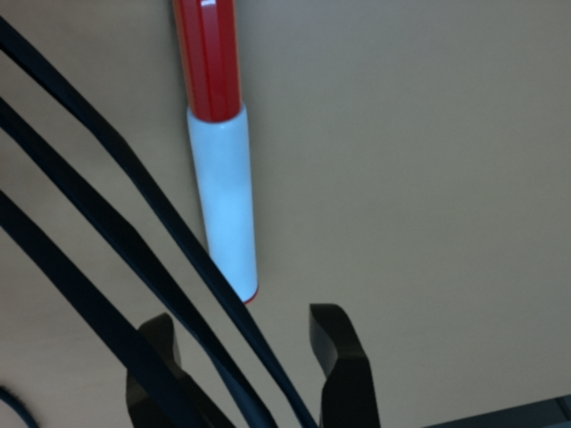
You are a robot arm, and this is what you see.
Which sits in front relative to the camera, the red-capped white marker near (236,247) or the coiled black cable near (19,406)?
The red-capped white marker
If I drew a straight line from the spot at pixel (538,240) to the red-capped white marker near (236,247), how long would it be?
178 millimeters
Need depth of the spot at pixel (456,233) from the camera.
237 millimeters
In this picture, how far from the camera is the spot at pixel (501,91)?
172 millimeters
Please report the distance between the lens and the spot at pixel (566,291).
325 millimeters
